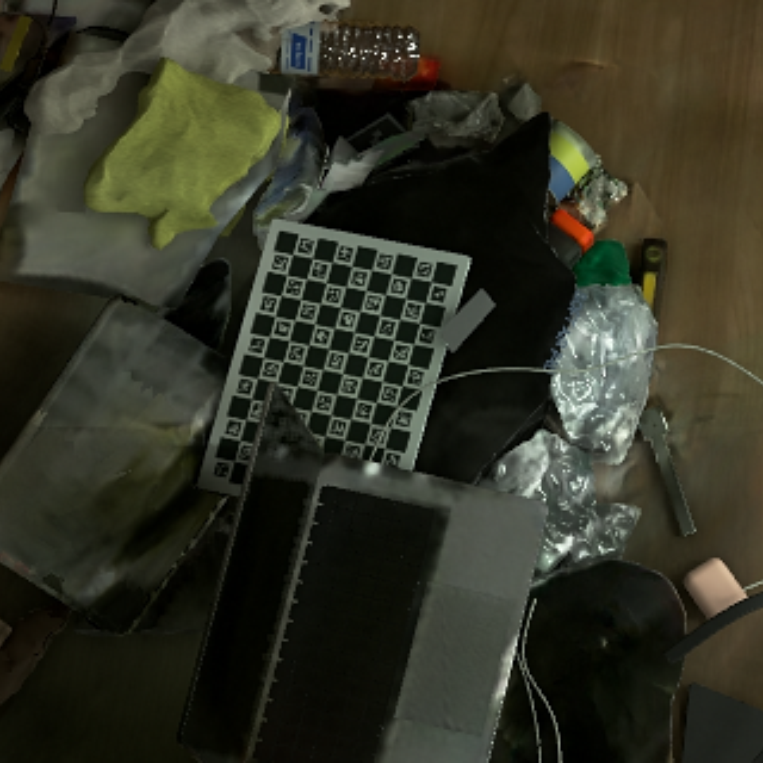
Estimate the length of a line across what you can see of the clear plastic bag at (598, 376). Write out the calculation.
Actual span ≈ 17.9 cm
Edges: (585, 452), (615, 286)
Apparent span = √((615 − 585)² + (452 − 286)²) = 169 px
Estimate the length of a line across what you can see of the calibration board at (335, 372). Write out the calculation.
Actual span ≈ 20.4 cm
Edges: (236, 345), (431, 399)
Apparent span = √((431 − 236)² + (399 − 345)²) = 202 px
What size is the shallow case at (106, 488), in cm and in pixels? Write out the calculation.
Actual span ≈ 29.0 cm
Edges: (41, 588), (204, 343)
Apparent span = √((204 − 41)² + (588 − 343)²) = 294 px
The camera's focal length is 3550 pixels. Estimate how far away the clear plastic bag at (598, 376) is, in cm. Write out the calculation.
Depth = focal length × actual span / apparent span = 3550 × 17.9 / 169 = 376.0 cm
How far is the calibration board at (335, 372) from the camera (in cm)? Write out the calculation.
Depth = focal length × actual span / apparent span = 3550 × 20.4 / 202 = 358.5 cm
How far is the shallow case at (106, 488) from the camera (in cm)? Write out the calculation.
Depth = focal length × actual span / apparent span = 3550 × 29.0 / 294 = 350.2 cm
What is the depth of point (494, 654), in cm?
341.4
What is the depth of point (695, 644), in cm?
346.0
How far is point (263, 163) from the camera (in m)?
3.612
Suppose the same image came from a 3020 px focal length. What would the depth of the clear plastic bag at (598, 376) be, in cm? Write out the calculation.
Depth = focal length × actual span / apparent span = 3020 × 17.9 / 169 = 319.9 cm
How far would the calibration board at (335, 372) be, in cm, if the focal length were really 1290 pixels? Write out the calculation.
Depth = focal length × actual span / apparent span = 1290 × 20.4 / 202 = 130.3 cm
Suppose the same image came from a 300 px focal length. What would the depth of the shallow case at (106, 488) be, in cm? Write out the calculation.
Depth = focal length × actual span / apparent span = 300 × 29.0 / 294 = 29.6 cm
